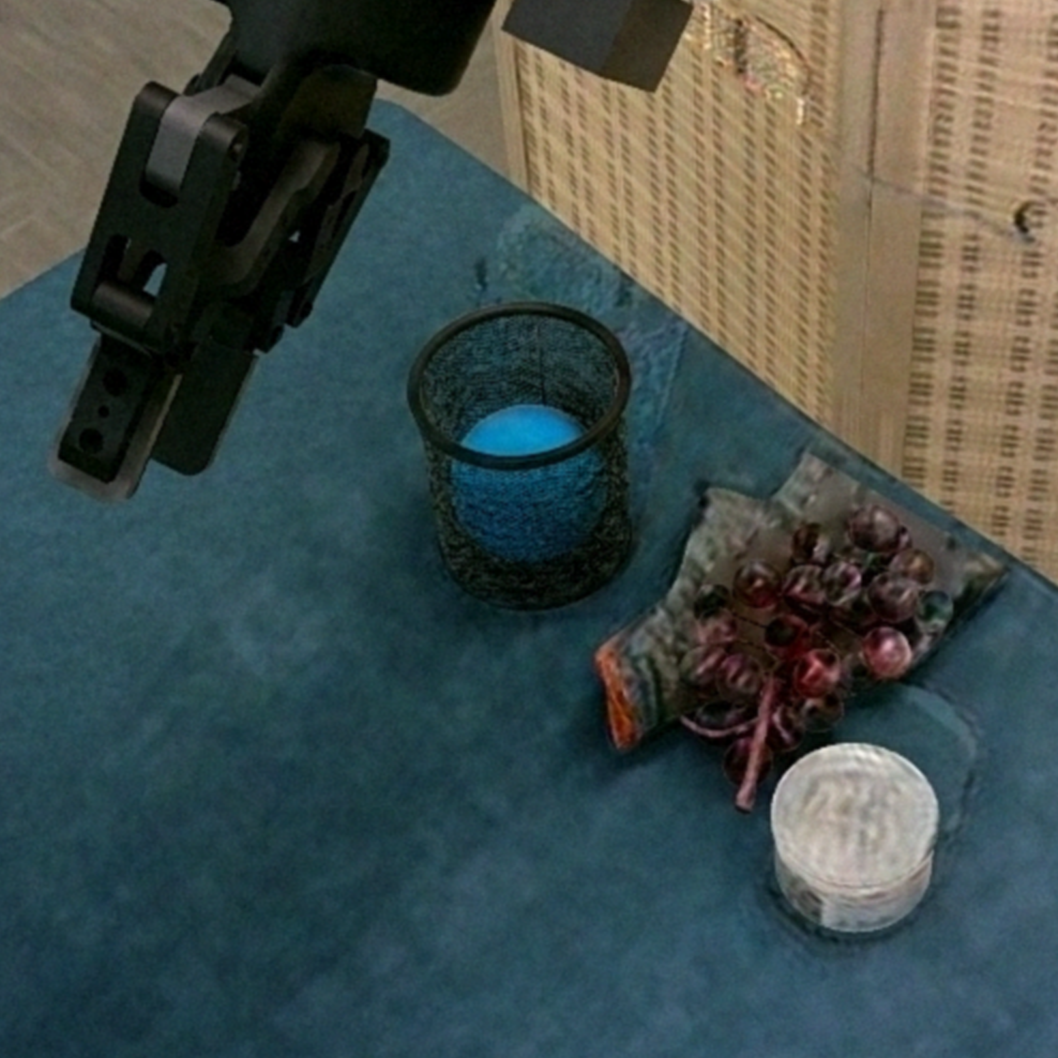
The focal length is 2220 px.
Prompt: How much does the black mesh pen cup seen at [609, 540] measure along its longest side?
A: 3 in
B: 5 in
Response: B

